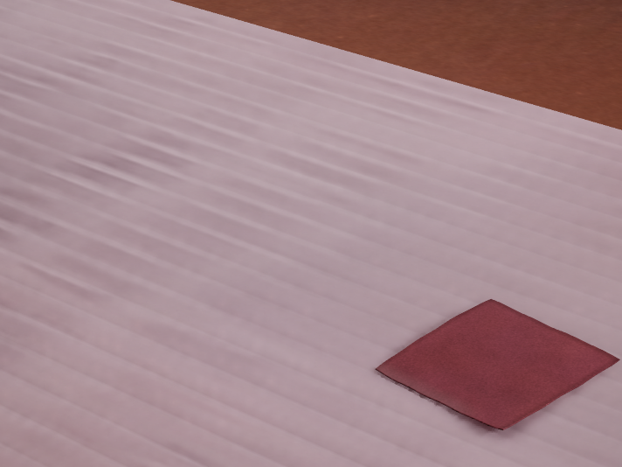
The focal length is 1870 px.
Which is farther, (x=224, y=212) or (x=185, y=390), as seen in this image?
(x=224, y=212)

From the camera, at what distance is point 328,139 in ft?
3.979

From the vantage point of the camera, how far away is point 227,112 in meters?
1.254

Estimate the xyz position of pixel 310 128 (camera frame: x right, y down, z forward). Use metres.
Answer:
(0.000, -0.069, 1.228)

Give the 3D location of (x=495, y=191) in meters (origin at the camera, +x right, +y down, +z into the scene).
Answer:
(0.113, -0.025, 1.141)

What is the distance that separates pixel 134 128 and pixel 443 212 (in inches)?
9.12

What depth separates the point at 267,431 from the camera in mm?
898

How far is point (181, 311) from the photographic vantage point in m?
1.005

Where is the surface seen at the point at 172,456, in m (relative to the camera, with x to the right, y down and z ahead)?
(-0.065, 0.105, 0.880)

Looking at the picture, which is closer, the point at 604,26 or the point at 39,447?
the point at 39,447

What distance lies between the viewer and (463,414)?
0.907 m

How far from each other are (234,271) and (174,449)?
181 mm

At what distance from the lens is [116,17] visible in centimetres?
141.8

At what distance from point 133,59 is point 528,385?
0.515 m

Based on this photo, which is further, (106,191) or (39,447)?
(106,191)

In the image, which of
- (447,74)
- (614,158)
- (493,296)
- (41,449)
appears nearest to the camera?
(41,449)

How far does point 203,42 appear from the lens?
1.372m

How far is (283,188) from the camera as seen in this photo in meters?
1.147

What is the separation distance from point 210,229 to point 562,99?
3.609 ft

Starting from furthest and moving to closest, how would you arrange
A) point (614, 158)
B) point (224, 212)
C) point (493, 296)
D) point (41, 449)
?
point (614, 158)
point (224, 212)
point (493, 296)
point (41, 449)

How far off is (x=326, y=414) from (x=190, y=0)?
1.584 m

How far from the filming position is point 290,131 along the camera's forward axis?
1226 mm

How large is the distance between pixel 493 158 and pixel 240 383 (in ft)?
1.036
